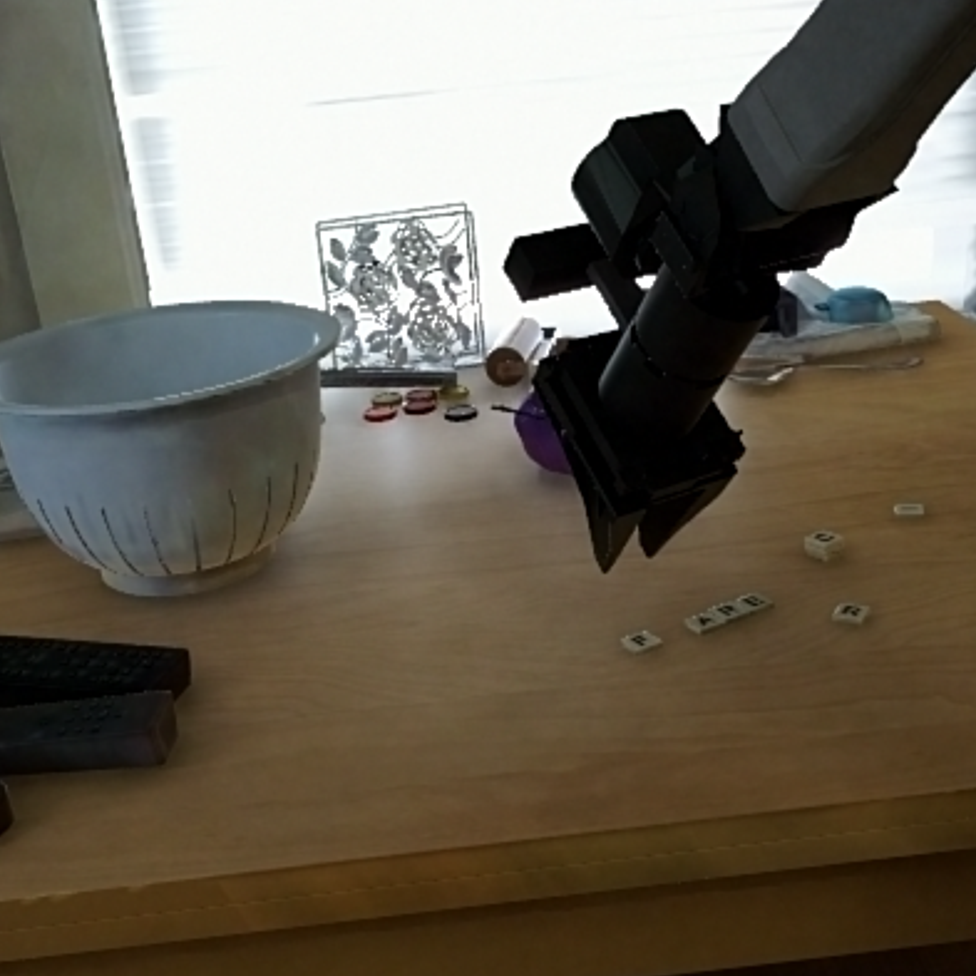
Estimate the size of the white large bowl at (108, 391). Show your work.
Real span: about 20.5 cm
Opposite edges: (3, 448), (320, 448)
Span in the image = 320 - 3 = 317 px
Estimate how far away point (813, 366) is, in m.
1.284
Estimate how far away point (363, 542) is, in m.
1.027
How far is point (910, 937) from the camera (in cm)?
73.0
